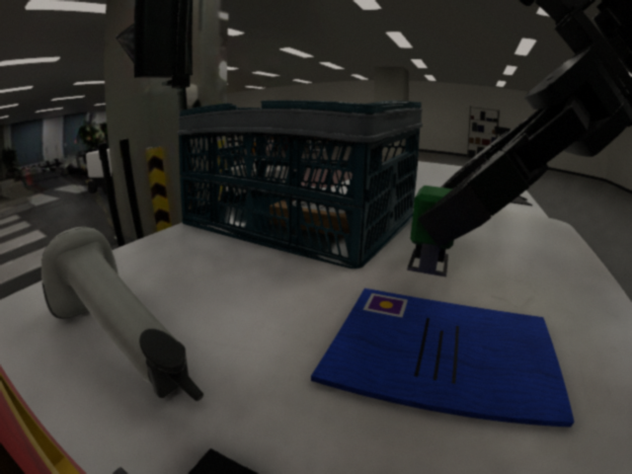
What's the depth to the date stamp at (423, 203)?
About 224 mm from the camera.
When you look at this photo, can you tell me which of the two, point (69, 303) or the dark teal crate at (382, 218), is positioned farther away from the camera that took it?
The dark teal crate at (382, 218), it's more distant.
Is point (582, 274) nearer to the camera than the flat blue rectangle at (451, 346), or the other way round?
Closer: the flat blue rectangle at (451, 346)
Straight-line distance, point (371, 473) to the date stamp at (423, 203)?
The distance is about 178 mm.
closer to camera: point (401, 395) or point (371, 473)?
The closer one is point (371, 473).
